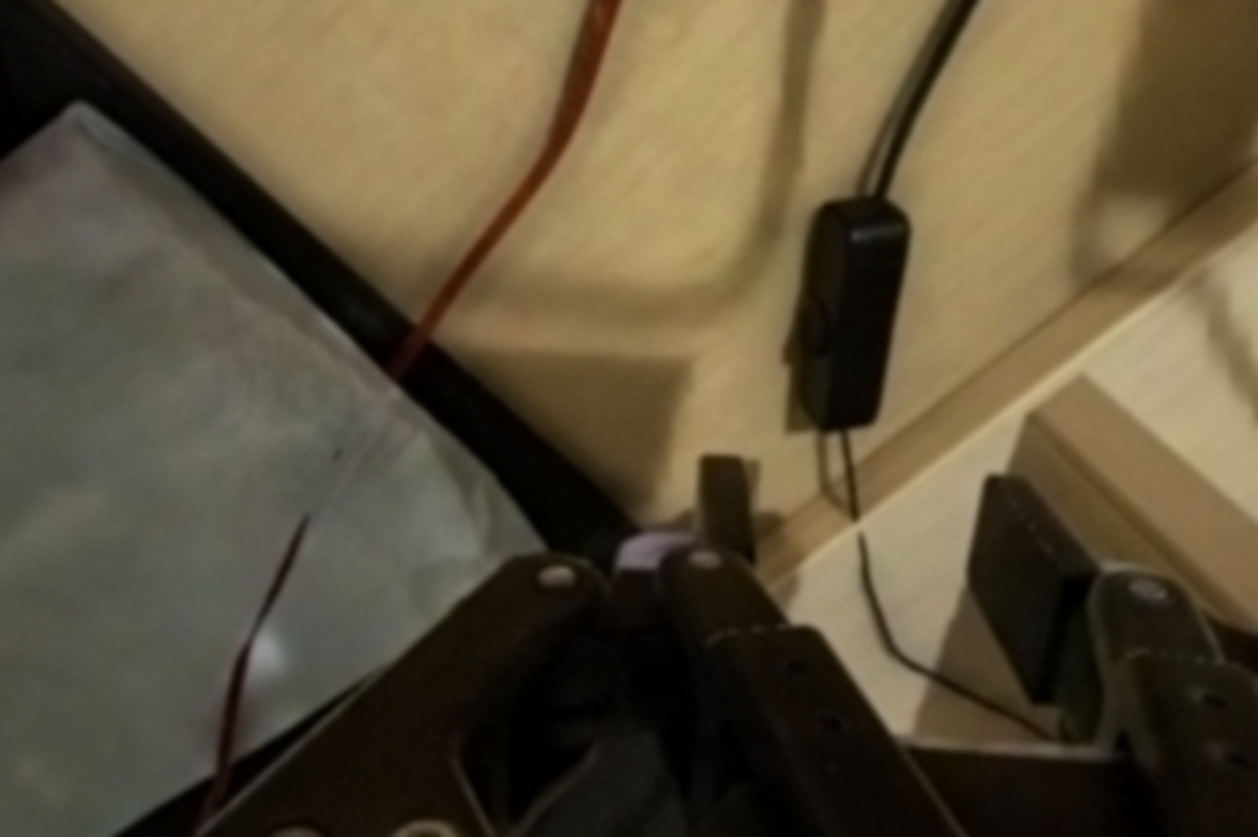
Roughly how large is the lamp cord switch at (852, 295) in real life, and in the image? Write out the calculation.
Actual span: about 5.8 cm
Edges: (830, 434), (869, 195)
Span in the image = sqrt((869 - 830)^2 + (434 - 195)^2) = 242 px
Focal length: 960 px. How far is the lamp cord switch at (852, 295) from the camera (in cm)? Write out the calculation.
Distance = focal length * actual span / span in the image = 960 * 5.8 / 242 = 23.0 cm
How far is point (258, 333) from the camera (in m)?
0.194
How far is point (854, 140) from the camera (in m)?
0.215
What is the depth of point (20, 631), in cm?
22.4
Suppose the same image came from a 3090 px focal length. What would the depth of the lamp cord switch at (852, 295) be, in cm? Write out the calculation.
Distance = focal length * actual span / span in the image = 3090 * 5.8 / 242 = 74.1 cm
